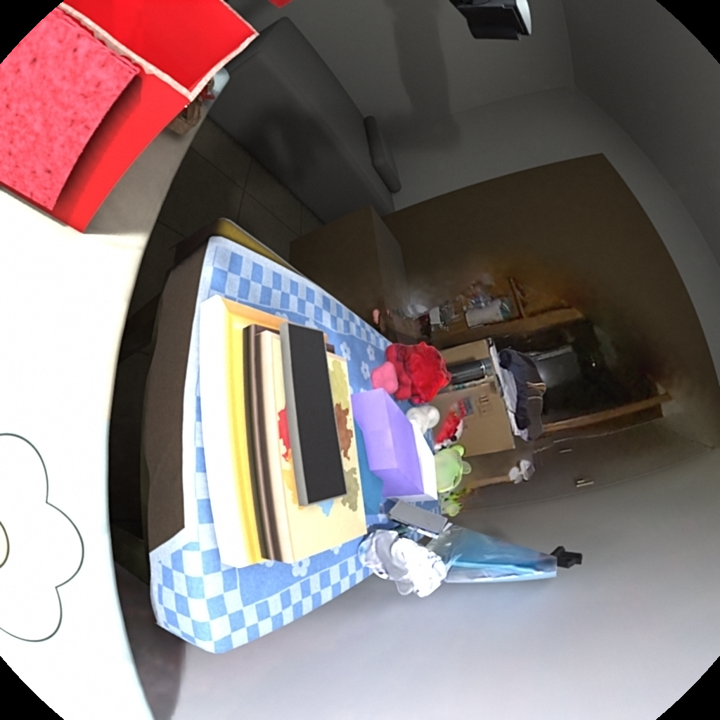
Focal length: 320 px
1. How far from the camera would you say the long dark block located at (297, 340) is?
Approximately 0.280 meters
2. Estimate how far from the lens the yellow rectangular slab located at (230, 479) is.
Approximately 0.219 meters
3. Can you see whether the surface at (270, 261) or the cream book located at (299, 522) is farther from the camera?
The surface at (270, 261)
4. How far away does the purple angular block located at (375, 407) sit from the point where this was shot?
Approximately 0.403 meters
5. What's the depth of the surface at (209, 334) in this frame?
Approximately 0.246 meters
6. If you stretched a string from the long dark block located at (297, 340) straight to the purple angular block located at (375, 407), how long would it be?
Approximately 0.164 meters
